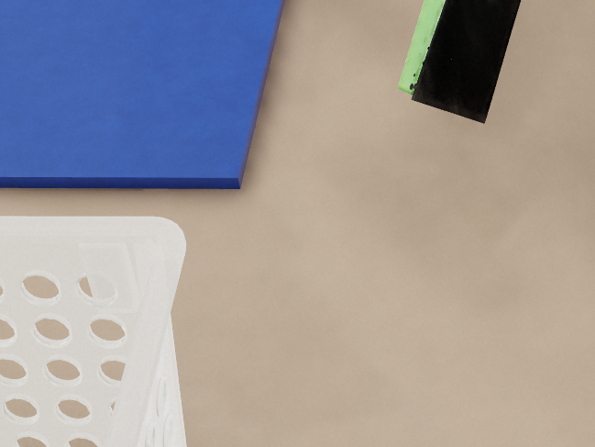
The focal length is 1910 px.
**How far into the scene is the blue square panel near (150, 60), counting from the camera?**
~0.537 meters

**Estimate depth: the point at (382, 432).**
~0.435 meters

**Give me the range from the camera to the point at (585, 71).**
~0.516 meters

**the depth at the point at (26, 157)?**
~0.513 meters

**I need to know if the point at (586, 40) is closer than 0.8 meters to the camera.**
Yes

**Estimate the camera's range to the point at (310, 222).**
~0.487 meters

**the depth at the point at (417, 404)?**
~0.439 meters

**distance from camera to the point at (336, 359)?**
~0.453 meters

